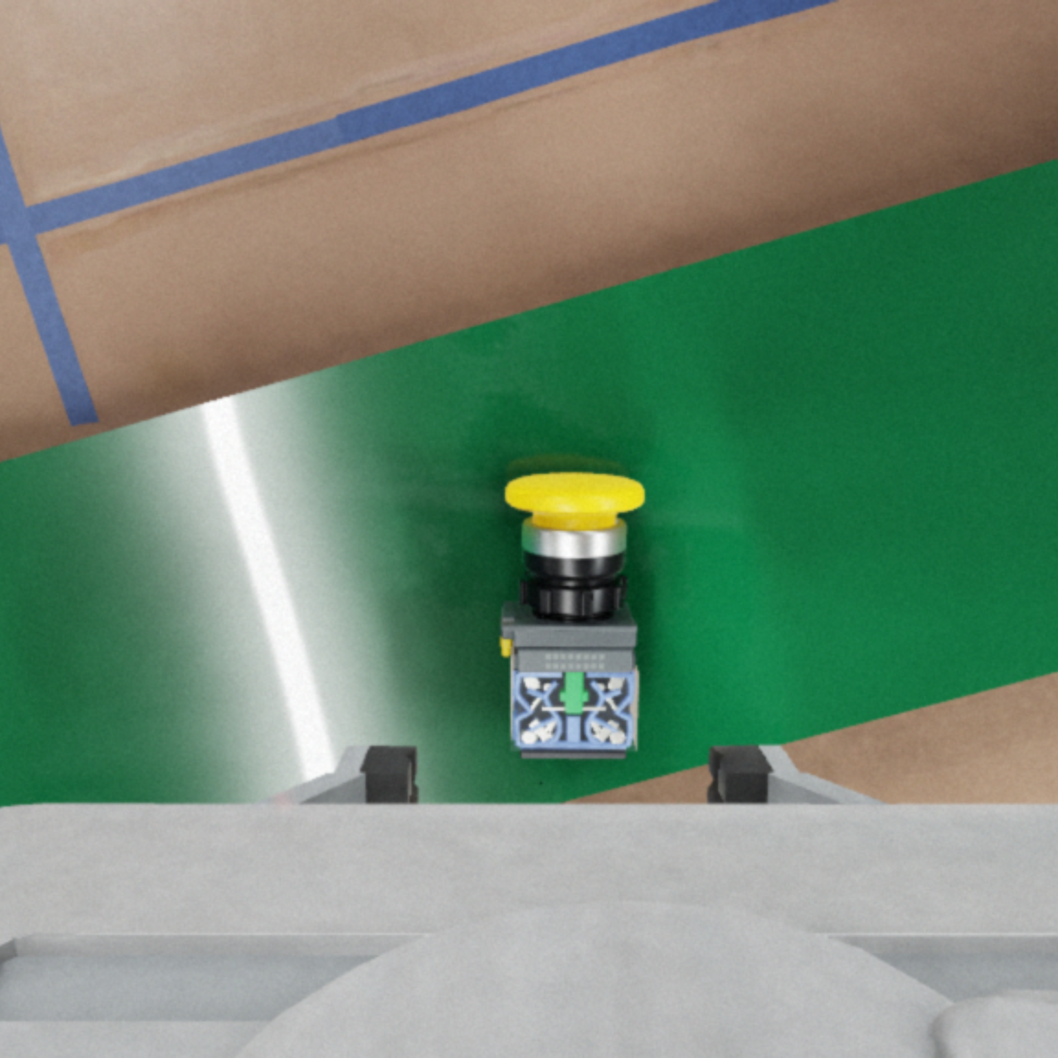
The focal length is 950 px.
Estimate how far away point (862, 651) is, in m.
0.30
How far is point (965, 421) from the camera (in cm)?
28.6
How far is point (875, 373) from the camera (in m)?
0.28
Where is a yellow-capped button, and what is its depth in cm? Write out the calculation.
Position in the image: (579, 618)
Edge pixels: (567, 758), (575, 473)
Size in pixels = sqrt((575 - 567)**2 + (758 - 473)**2) = 285 px
Physical size ~ 8.0 cm
Distance from the camera = focal length * physical size / size in pixels = 950 * 8.0 / 285 = 26.7 cm
